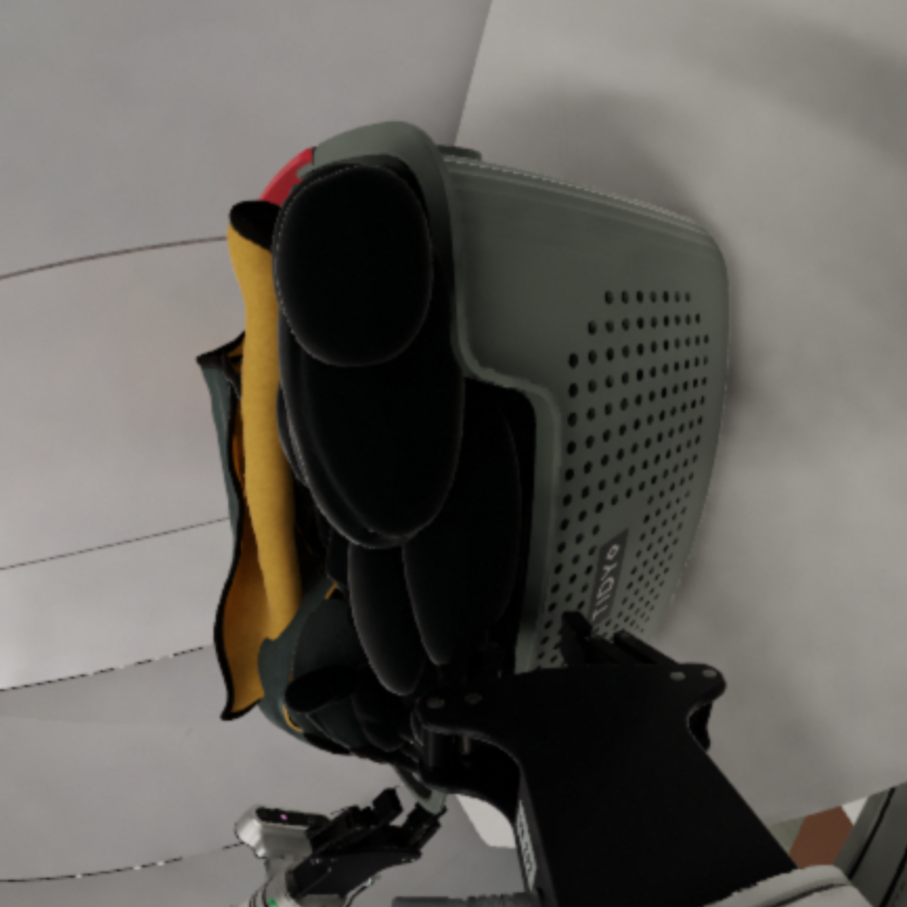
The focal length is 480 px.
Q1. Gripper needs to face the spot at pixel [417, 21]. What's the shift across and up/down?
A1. 51mm left and 426mm up

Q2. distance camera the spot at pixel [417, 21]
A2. 306mm

